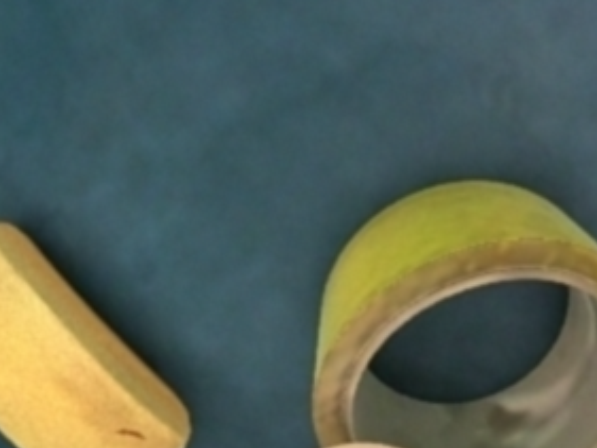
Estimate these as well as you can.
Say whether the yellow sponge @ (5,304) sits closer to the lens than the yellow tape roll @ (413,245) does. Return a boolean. false
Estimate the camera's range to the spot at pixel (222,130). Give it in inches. 6.6 in
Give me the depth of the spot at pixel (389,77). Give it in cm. 15.7 cm
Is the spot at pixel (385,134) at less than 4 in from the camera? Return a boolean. false
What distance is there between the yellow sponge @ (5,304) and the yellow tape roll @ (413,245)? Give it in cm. 13.9 cm
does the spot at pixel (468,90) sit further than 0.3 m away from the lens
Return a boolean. false
